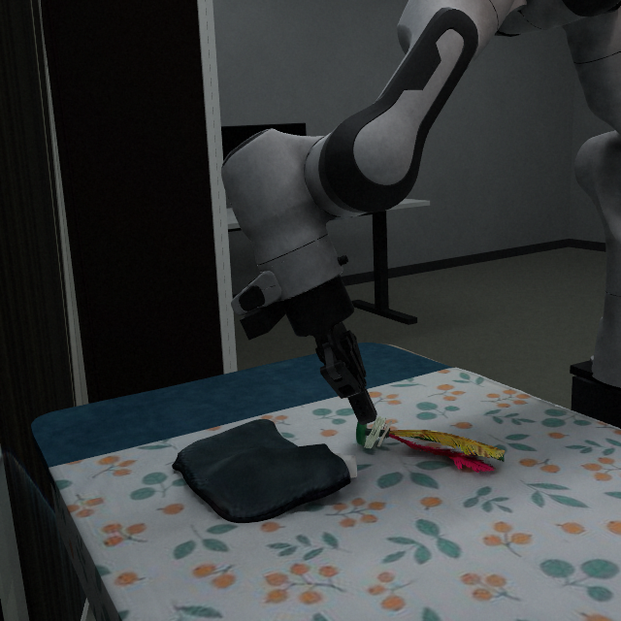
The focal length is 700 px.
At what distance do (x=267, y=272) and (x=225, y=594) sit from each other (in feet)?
1.083

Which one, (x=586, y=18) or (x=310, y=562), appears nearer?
(x=310, y=562)

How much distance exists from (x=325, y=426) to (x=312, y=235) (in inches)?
14.10

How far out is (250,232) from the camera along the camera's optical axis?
77.2 cm

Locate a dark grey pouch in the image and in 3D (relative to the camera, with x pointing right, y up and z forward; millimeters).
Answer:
[267,463], at (-50, -179, 823)

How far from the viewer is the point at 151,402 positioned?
3.789 feet

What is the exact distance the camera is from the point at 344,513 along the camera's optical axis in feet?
2.573

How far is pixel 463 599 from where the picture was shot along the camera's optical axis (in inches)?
24.88

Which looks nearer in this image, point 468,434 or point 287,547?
point 287,547

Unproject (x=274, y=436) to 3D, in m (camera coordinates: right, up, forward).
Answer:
(-0.051, -0.175, 0.980)

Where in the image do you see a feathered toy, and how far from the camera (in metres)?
(416, 434), 0.916 metres

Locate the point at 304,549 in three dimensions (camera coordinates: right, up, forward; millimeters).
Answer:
(-6, -245, 720)

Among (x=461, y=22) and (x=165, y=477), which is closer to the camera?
(x=461, y=22)

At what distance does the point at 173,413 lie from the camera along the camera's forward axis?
1.101 m

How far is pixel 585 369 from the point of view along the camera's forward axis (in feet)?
3.820

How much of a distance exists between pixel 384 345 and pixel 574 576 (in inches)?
30.09

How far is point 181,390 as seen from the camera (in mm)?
1202

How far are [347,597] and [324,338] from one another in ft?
0.882

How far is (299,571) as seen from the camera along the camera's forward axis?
68.4 centimetres
